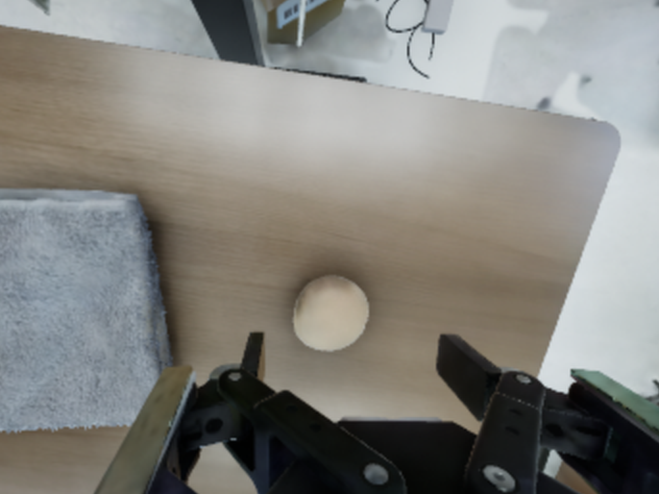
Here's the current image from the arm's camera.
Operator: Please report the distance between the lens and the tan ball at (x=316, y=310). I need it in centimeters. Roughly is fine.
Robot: 19 cm
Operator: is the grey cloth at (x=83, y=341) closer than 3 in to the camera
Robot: no
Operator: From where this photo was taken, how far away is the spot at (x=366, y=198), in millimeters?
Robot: 219 mm
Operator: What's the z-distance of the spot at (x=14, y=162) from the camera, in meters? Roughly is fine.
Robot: 0.18 m
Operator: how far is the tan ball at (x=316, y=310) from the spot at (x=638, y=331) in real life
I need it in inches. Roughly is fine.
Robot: 54 in
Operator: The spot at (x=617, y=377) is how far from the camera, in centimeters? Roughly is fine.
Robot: 114 cm
